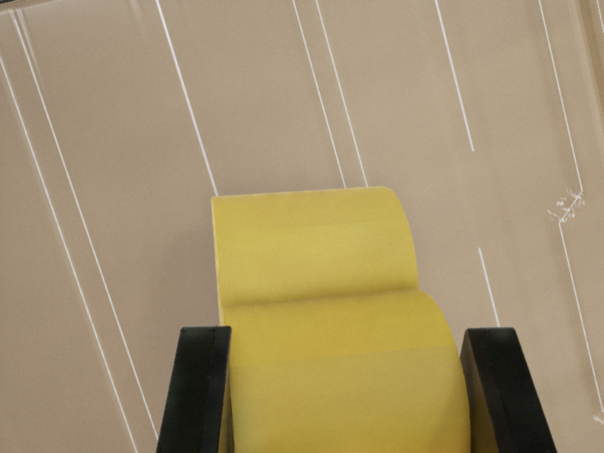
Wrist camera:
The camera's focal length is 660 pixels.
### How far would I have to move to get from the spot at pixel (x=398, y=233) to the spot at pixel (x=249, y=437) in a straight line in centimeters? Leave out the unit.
4

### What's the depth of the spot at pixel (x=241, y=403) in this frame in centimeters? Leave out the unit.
8

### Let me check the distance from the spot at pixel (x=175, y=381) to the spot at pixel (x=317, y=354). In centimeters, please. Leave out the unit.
2

